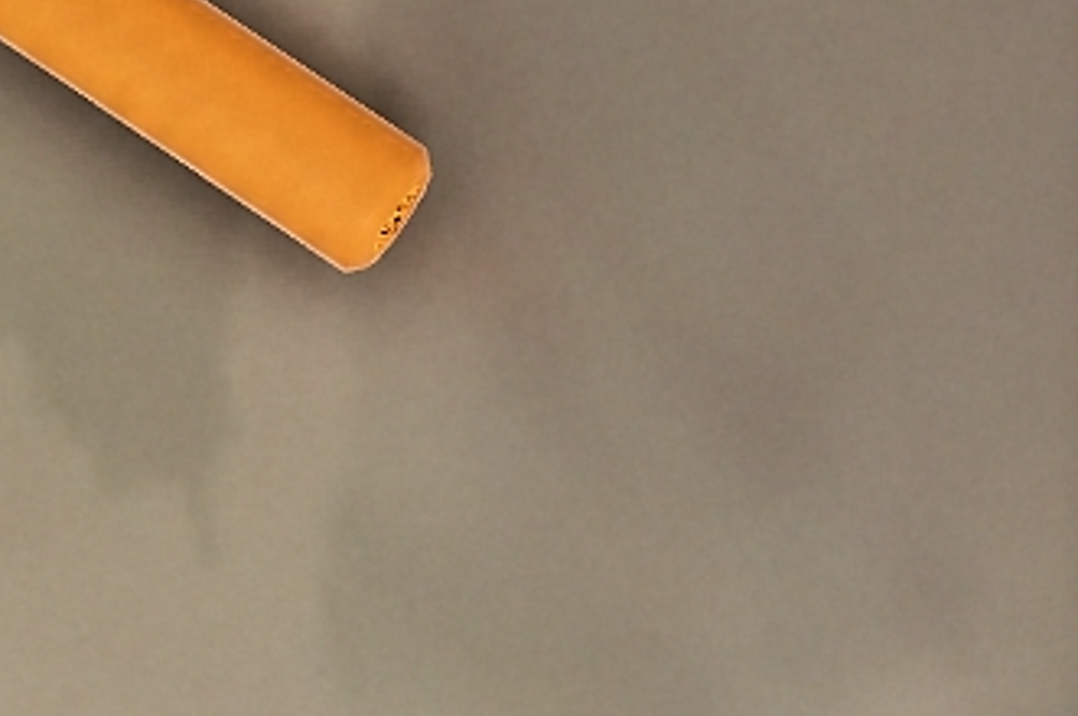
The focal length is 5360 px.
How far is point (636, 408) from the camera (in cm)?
46.5
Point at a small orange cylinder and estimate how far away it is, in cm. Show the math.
Pixel: (291, 131)
Endpoints: (154, 142), (236, 20)
Size in pixels = sqrt((236 - 154)^2 + (142 - 20)^2) = 147 px
True size ≈ 1.3 cm
Depth = focal length * true size / size in pixels = 5360 * 1.3 / 147 = 47.4 cm
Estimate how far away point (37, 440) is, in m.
0.47
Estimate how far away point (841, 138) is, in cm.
47.0
